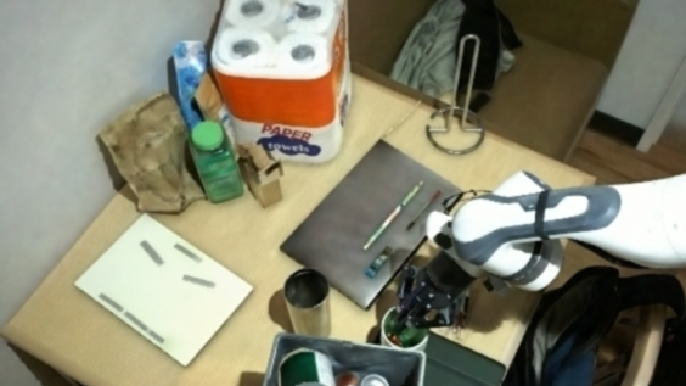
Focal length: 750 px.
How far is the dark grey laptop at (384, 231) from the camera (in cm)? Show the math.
Physical size ≈ 22.8 cm
Endpoints: (333, 189), (413, 255)
Size in the image = sqrt((413 - 333)^2 + (255 - 189)^2) = 104 px
Depth = focal length * physical size / size in the image = 750 * 22.8 / 104 = 164.4 cm
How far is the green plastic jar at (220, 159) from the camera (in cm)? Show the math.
Physical size ≈ 7.7 cm
Endpoints: (197, 167), (234, 155)
Size in the image = sqrt((234 - 197)^2 + (167 - 155)^2) = 39 px
Depth = focal length * physical size / size in the image = 750 * 7.7 / 39 = 148.1 cm
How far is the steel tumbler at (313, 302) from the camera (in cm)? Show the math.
Physical size ≈ 7.4 cm
Endpoints: (287, 304), (329, 301)
Size in the image = sqrt((329 - 287)^2 + (304 - 301)^2) = 42 px
Depth = focal length * physical size / size in the image = 750 * 7.4 / 42 = 132.1 cm
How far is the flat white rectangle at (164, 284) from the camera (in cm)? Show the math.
Physical size ≈ 20.4 cm
Endpoints: (132, 328), (194, 246)
Size in the image = sqrt((194 - 132)^2 + (328 - 246)^2) = 103 px
Depth = focal length * physical size / size in the image = 750 * 20.4 / 103 = 148.5 cm
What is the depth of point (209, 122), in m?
1.473
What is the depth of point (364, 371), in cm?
115.7
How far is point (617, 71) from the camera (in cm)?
240.4
